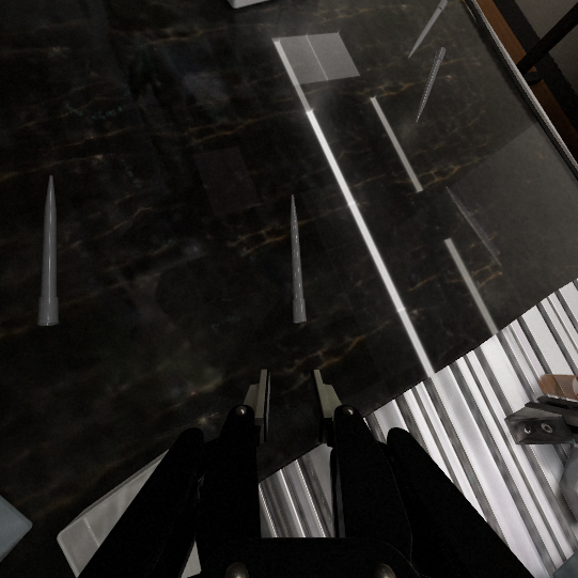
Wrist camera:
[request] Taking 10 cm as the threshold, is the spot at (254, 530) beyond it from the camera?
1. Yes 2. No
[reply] 2
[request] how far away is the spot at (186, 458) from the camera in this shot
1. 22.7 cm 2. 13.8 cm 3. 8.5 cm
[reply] 3
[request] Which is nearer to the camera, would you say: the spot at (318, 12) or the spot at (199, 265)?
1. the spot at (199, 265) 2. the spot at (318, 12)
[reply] 1
